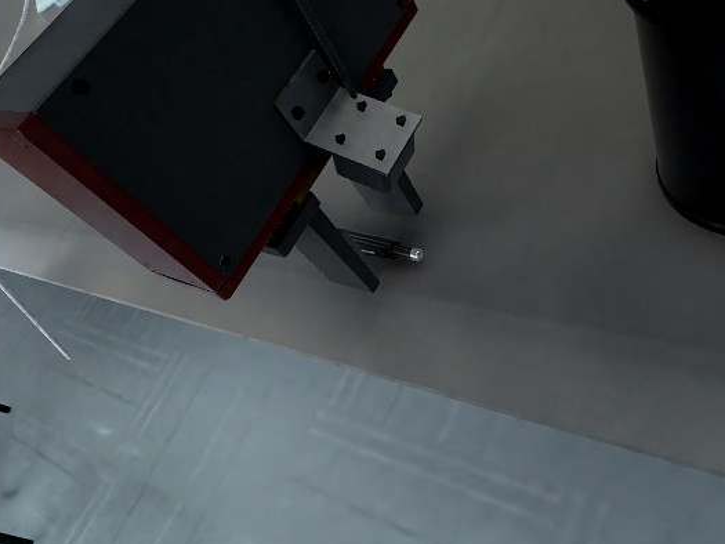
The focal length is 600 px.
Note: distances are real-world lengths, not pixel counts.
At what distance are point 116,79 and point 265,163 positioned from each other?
0.057 meters

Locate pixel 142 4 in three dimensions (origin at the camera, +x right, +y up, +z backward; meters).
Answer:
(-0.059, 0.072, -0.163)

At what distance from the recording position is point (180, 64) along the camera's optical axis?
0.174 m

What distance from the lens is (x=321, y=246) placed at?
25.4cm

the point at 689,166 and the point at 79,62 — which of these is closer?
the point at 79,62

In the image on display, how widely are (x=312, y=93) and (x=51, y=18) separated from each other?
2.487 ft

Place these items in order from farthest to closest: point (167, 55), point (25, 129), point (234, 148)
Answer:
point (234, 148) → point (167, 55) → point (25, 129)

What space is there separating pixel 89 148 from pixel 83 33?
0.110 ft

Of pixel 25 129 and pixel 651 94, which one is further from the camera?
pixel 651 94

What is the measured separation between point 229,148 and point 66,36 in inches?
2.11

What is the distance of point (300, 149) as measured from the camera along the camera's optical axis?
0.709 feet

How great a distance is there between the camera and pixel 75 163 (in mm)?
158

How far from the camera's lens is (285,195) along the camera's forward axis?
215 mm

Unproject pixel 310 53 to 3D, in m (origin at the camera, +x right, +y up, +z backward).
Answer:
(-0.018, 0.077, -0.210)

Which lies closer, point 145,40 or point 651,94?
point 145,40

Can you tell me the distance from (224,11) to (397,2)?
3.52 inches

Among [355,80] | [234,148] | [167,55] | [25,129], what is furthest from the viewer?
[355,80]

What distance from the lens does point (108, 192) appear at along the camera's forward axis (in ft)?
0.544

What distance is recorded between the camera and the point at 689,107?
0.188 metres

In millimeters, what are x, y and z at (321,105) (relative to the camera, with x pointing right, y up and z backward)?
(-15, 61, -217)

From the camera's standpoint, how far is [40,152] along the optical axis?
0.501 feet

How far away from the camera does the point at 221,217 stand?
196mm
